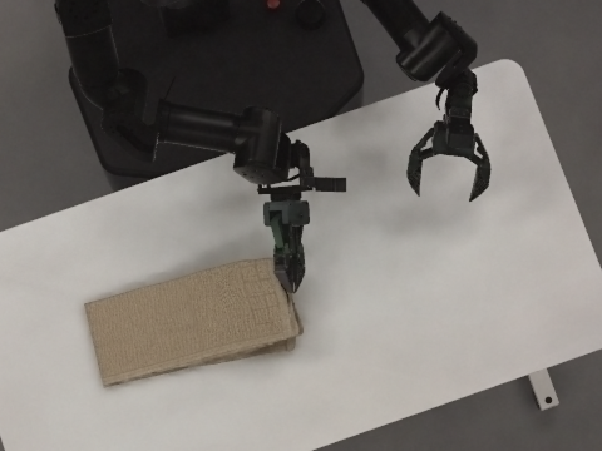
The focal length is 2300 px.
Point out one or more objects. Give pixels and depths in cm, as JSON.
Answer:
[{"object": "long brown towel", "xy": [217, 311], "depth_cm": 437.9}]

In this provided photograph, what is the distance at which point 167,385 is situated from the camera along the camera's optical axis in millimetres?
4398

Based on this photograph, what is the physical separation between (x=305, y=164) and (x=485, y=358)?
510 millimetres

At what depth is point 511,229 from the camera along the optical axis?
4.454 m

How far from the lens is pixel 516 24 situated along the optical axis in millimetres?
5359

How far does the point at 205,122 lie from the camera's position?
167.33 inches

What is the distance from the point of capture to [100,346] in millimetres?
4403

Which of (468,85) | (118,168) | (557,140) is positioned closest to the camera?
(468,85)

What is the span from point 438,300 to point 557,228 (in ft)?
0.889

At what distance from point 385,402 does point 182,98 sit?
967 mm

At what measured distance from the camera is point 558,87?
5.326 meters

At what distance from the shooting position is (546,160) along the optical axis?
448.3cm

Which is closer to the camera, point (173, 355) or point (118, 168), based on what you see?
point (173, 355)

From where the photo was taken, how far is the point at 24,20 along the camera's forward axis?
537.5 cm

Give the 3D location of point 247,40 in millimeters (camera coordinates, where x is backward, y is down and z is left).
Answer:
(-5027, -405, 117)

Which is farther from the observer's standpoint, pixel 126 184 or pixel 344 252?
pixel 126 184

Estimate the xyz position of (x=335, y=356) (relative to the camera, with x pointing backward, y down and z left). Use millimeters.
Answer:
(-4405, 251, -66)

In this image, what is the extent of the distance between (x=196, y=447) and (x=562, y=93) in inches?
56.83
